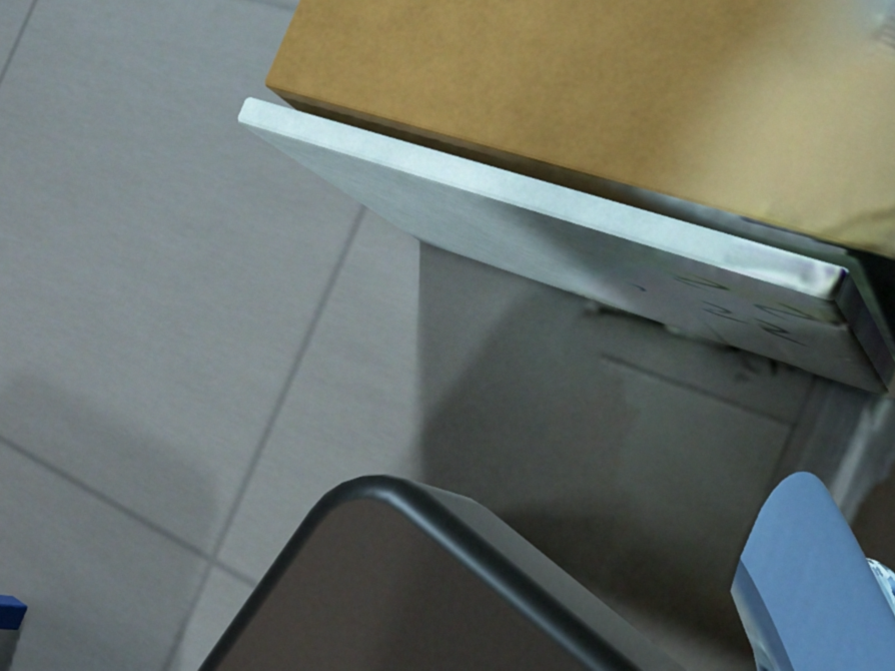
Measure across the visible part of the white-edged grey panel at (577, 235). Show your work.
Real size ≈ 48.4 cm
Edge pixels: (238, 121), (883, 339)
Size in pixels = √((883 − 238)² + (339 − 121)²) = 681 px
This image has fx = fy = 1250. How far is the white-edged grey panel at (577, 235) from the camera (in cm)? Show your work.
Depth = focal length × real size ÷ size in pixels = 1250 × 48.4 ÷ 681 = 88.8 cm
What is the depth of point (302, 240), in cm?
135.5
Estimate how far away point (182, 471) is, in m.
1.363
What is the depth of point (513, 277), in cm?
121.9
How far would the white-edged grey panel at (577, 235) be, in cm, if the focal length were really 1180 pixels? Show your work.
Depth = focal length × real size ÷ size in pixels = 1180 × 48.4 ÷ 681 = 83.9 cm
